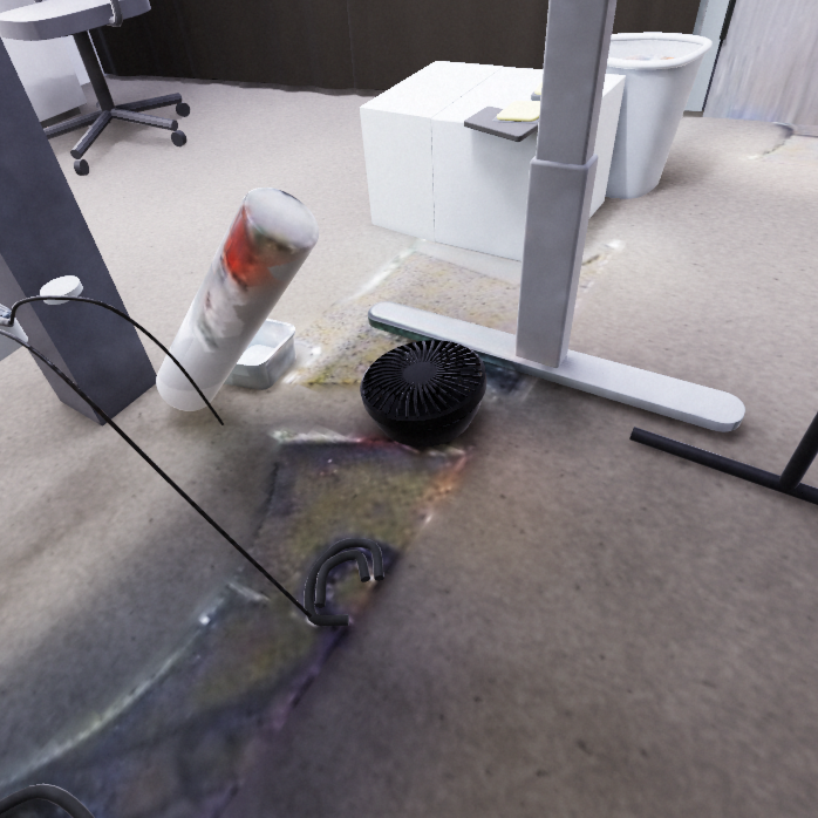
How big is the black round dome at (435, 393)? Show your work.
Actual size: about 19.8 cm
Opposite edges: (360, 393), (484, 393)
Size in pixels = 484 - 360 = 124 px
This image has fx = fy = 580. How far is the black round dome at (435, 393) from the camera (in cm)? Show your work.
Distance = focal length * actual size / size in pixels = 580 * 19.8 / 124 = 92.6 cm
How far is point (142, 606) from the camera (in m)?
0.80
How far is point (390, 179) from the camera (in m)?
1.41
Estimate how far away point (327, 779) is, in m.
0.62
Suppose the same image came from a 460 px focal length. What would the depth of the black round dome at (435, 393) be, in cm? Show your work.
Distance = focal length * actual size / size in pixels = 460 * 19.8 / 124 = 73.5 cm
